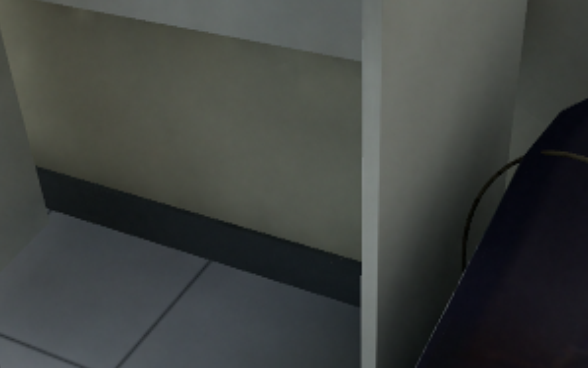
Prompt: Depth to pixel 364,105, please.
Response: 81 cm

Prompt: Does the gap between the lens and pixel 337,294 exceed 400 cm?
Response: No

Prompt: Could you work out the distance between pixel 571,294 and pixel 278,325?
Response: 91 cm

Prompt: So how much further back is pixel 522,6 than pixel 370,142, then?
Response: 37 cm

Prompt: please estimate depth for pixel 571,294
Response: 82 cm

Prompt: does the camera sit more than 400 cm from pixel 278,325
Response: No

